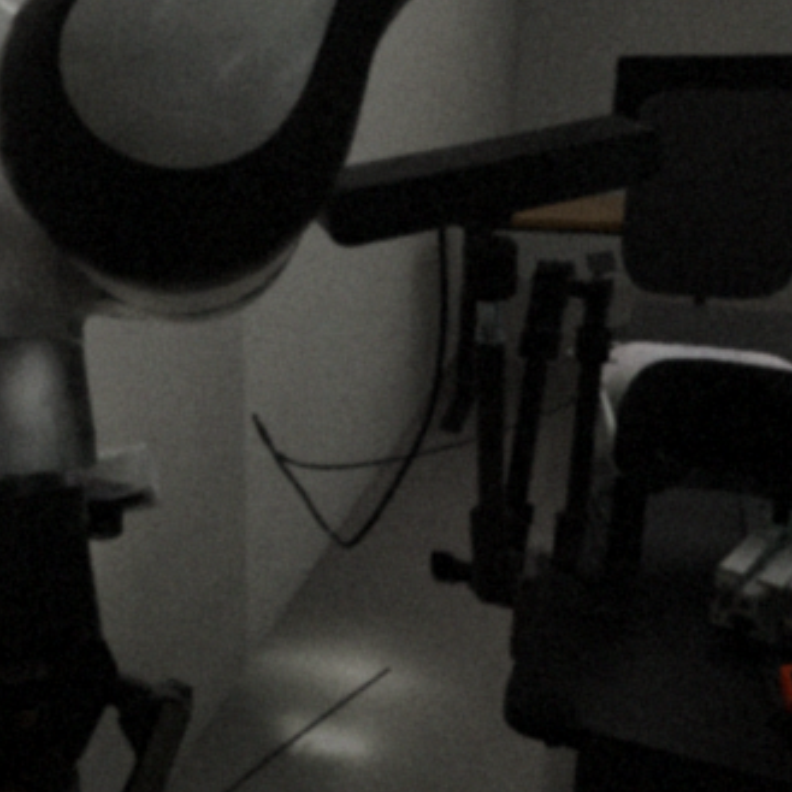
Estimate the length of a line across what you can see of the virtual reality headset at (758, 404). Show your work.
Actual size ≈ 10.0 cm
Endpoints: (750, 495), (763, 354)
Size in the image = √((763 − 750)² + (495 − 354)²) = 142 px
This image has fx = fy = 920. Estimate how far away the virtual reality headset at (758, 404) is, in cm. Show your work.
Distance from the camera = focal length × actual size / size in the image = 920 × 10.0 / 142 = 64.8 cm
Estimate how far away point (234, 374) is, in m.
1.639
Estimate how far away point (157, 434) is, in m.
1.374
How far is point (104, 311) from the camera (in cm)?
36.1
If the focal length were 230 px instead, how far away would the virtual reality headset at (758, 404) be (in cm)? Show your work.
Distance from the camera = focal length × actual size / size in the image = 230 × 10.0 / 142 = 16.2 cm
